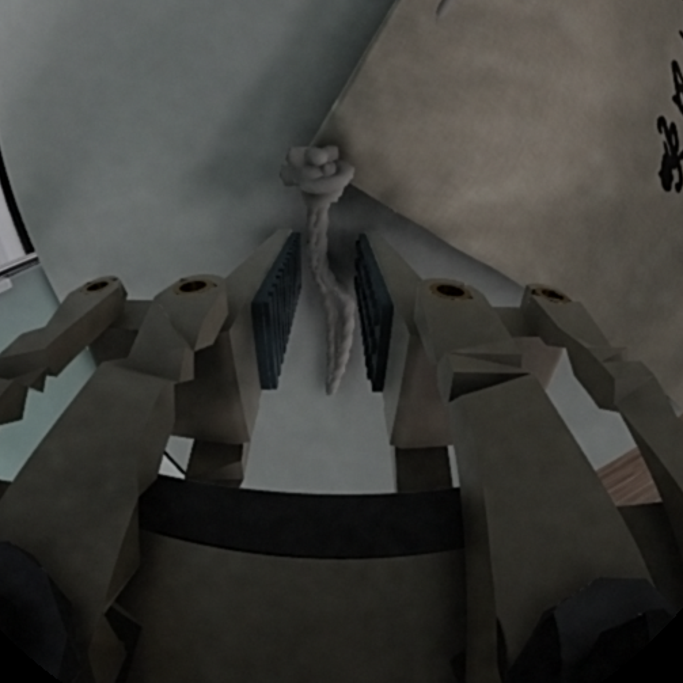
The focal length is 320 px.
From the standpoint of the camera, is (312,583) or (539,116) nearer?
(312,583)

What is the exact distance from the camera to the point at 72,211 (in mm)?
103

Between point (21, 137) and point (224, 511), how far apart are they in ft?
0.691

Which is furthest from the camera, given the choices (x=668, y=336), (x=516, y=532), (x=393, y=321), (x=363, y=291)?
(x=668, y=336)

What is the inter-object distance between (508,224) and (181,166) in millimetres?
114

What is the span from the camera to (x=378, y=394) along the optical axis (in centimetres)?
13.3

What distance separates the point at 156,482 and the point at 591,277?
139 mm

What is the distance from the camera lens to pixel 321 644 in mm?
12

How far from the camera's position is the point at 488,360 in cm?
2.9

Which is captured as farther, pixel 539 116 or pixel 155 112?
pixel 155 112

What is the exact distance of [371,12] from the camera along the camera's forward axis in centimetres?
6.3

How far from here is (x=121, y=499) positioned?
0.052ft

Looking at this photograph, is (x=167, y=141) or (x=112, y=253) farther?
(x=112, y=253)

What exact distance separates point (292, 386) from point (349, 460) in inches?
2.06

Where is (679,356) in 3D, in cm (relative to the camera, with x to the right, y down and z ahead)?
(17.8, 1.6, 10.2)

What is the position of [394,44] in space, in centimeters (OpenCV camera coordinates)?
(1.3, -6.9, 5.1)

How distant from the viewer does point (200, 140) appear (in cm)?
8.8

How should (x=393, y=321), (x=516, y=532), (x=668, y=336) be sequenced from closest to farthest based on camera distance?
(x=516, y=532)
(x=393, y=321)
(x=668, y=336)

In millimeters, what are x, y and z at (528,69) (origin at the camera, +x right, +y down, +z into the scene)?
(54, -73, 55)

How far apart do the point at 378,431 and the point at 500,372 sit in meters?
0.123

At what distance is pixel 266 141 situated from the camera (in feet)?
0.290

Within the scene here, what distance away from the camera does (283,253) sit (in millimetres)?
76

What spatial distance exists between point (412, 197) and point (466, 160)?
18 mm
